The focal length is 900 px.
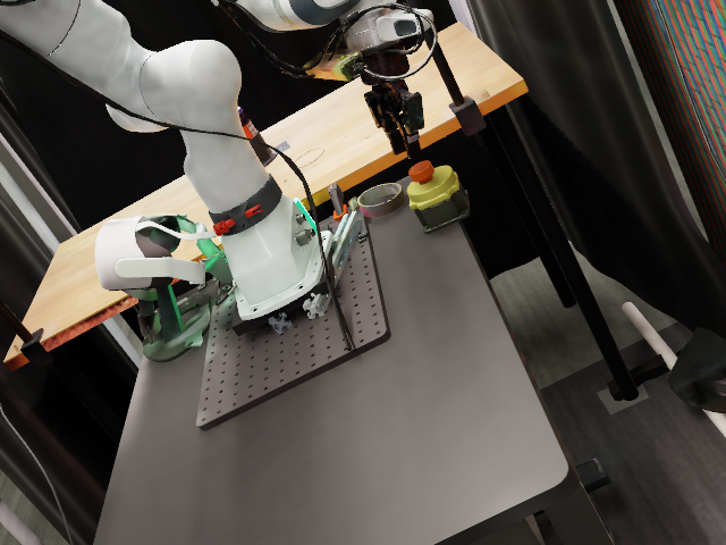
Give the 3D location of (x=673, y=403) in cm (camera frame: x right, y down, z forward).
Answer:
(71.5, 30.2, 207.7)

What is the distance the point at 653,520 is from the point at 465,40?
1.139 meters

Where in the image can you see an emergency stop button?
(435, 190)

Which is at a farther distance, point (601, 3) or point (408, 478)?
point (601, 3)

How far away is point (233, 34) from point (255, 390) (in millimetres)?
1503

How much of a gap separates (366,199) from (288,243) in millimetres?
286

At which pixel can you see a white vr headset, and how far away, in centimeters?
(146,248), 144.7 centimeters

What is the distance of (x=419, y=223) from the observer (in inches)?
58.23

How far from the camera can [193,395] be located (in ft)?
4.520

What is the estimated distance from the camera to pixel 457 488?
0.931 m

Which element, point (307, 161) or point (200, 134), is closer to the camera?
point (200, 134)

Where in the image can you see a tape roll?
(371,212)

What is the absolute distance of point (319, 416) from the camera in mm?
1164

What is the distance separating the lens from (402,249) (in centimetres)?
143.3

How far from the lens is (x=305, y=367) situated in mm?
1257

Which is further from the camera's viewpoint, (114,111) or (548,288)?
(548,288)

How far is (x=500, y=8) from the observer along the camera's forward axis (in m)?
2.064

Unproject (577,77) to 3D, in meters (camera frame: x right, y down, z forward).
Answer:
(0.454, -0.410, 1.901)

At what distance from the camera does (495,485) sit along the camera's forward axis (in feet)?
2.981

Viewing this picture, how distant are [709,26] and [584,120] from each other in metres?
0.583
